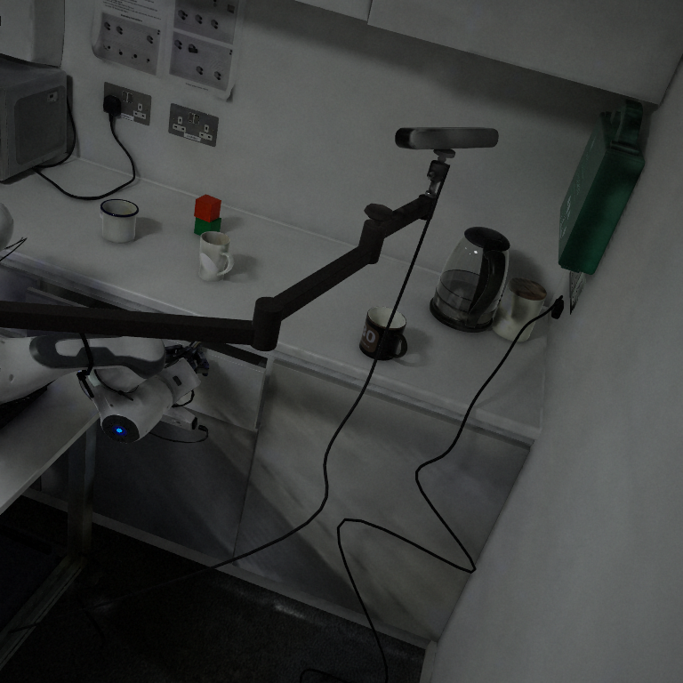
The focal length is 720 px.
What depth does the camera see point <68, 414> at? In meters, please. 1.48 m or so.
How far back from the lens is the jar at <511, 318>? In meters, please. Looks like 1.79 m.
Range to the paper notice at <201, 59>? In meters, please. It's about 1.92 m away.
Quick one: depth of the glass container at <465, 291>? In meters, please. Looks like 1.75 m.
